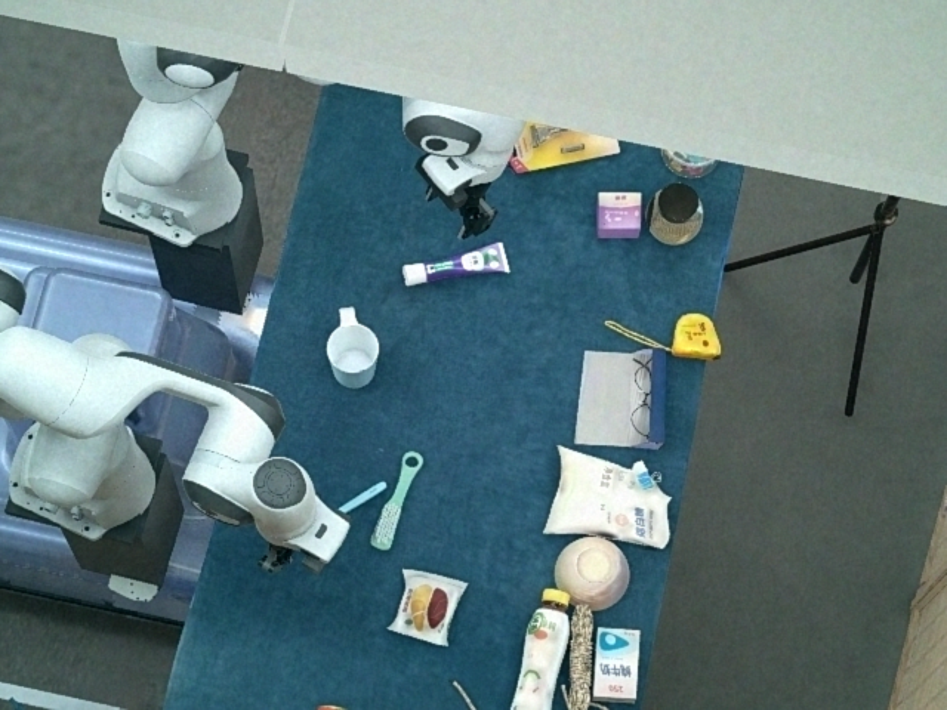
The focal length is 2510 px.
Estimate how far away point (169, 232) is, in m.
4.025
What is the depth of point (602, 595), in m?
3.829
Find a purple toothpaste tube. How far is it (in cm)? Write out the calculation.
Pixel: (493, 259)
Opposite edges: (424, 267), (505, 256)
Apparent span = √((505 − 424)² + (267 − 256)²) = 82 px
Actual span ≈ 13.7 cm
Depth = focal length × actual span / apparent span = 2510 × 13.7 / 82 = 419.4 cm
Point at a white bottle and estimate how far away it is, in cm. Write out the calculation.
Pixel: (552, 636)
Opposite edges: (523, 653), (562, 661)
Apparent span = √((562 − 523)² + (661 − 653)²) = 40 px
Actual span ≈ 5.8 cm
Depth = focal length × actual span / apparent span = 2510 × 5.8 / 40 = 363.9 cm
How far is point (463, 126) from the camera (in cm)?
359.7
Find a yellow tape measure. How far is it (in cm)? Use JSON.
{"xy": [700, 345], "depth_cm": 396.9}
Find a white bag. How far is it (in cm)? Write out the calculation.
Pixel: (580, 499)
Opposite edges: (558, 490), (667, 509)
Apparent span = √((667 − 558)² + (509 − 490)²) = 111 px
Actual span ≈ 17.1 cm
Depth = focal length × actual span / apparent span = 2510 × 17.1 / 111 = 386.7 cm
